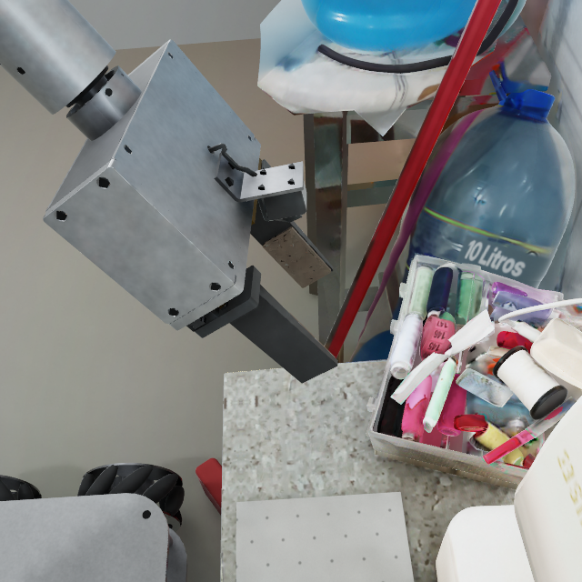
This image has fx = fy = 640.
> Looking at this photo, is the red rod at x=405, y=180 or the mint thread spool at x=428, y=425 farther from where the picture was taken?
the red rod
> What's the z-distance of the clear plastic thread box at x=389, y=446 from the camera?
45.8 centimeters
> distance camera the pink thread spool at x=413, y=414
45.1 centimeters
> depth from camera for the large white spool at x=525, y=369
43.9 centimeters
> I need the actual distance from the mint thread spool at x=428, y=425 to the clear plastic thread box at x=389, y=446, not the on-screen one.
3.3 centimeters
